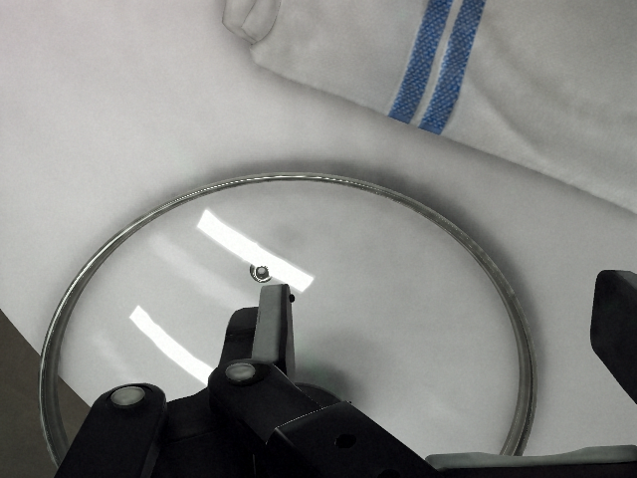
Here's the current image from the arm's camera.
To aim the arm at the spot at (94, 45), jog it 11.9 cm to the left and 5.0 cm up.
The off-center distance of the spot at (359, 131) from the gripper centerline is 0.7 cm to the left.
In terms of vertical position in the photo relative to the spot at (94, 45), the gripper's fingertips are further down.
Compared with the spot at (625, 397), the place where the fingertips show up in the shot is higher.
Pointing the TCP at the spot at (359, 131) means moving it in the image up.
